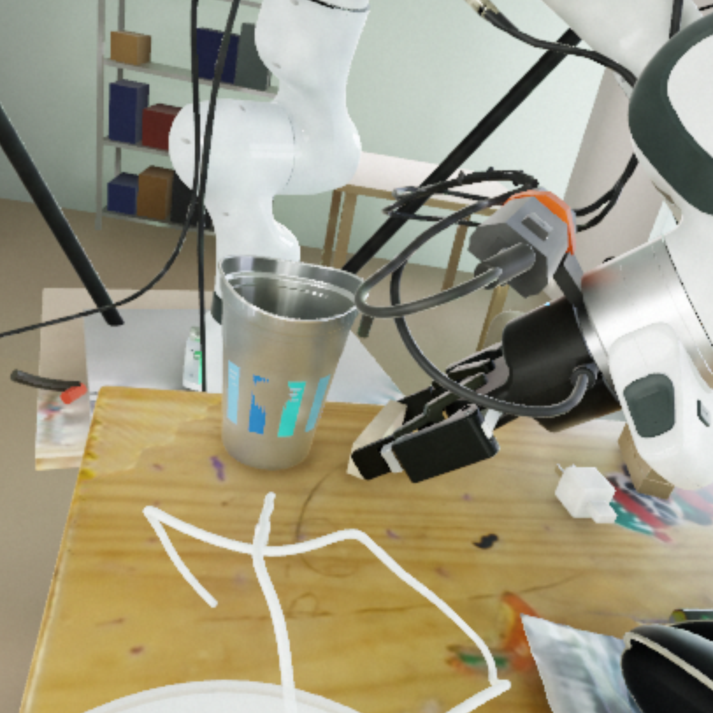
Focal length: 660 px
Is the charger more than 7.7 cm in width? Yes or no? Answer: No
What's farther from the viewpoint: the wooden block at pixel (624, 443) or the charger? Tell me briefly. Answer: The wooden block.
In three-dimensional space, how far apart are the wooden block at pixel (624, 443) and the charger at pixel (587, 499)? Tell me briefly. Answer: ~12.6 cm
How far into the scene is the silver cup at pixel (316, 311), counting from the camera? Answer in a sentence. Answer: Its depth is about 45.6 cm.
